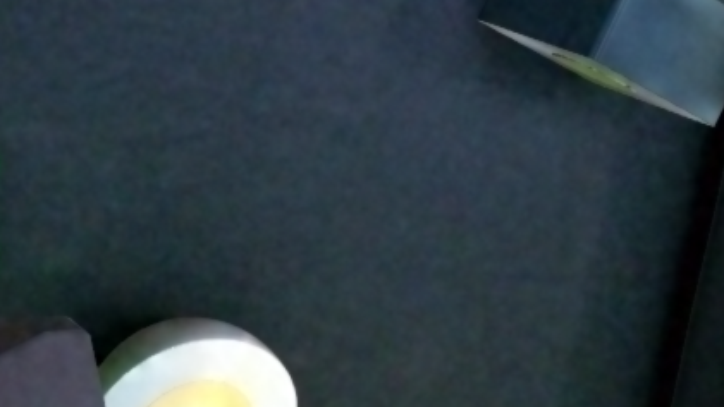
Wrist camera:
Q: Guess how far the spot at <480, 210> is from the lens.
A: 11.3 inches
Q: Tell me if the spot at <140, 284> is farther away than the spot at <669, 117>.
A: no
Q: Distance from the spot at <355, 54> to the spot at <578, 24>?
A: 1.7 inches
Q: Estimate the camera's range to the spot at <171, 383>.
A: 9.2 inches
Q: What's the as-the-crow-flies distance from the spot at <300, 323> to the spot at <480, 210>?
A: 1.8 inches
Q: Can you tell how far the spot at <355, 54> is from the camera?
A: 10.2 inches
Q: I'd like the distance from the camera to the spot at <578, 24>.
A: 9.7 inches
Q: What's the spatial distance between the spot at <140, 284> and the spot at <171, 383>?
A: 1.0 inches
